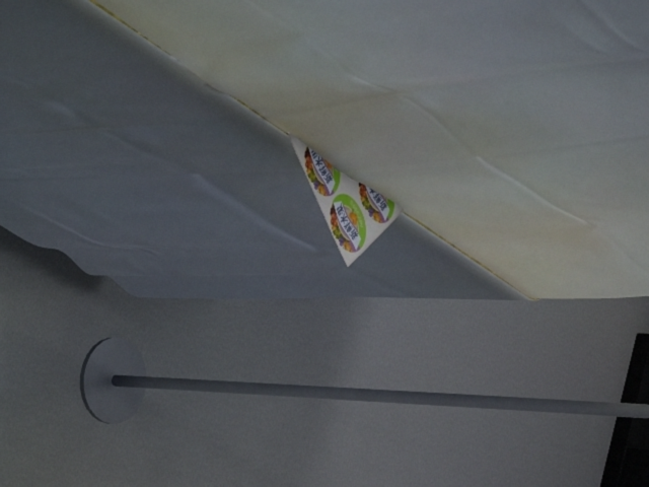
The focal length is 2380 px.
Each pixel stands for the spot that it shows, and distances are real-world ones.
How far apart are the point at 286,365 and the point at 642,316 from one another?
950 millimetres

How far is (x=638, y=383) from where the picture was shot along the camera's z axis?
4.21 metres

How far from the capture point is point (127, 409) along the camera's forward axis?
3.31 meters

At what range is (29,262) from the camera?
125.31 inches

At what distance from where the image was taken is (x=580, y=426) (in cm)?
413.2

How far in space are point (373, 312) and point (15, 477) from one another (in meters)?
0.76

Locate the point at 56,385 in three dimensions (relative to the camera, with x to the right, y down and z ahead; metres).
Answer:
(-0.363, 0.192, 3.219)

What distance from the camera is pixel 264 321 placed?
3.53m

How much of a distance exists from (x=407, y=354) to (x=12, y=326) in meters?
0.83

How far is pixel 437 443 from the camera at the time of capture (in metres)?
3.83

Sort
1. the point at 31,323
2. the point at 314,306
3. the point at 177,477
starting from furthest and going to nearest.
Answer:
the point at 314,306 > the point at 177,477 > the point at 31,323

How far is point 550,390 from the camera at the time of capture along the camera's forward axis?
13.337 ft

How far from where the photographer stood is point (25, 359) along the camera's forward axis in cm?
317.8

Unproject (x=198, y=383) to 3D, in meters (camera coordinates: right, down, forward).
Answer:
(-0.169, 0.186, 3.174)

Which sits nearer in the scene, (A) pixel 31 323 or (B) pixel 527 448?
(A) pixel 31 323

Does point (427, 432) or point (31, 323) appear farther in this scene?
point (427, 432)

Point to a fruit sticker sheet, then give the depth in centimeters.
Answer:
(341, 199), 253.1 centimeters

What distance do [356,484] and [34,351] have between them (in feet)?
2.30
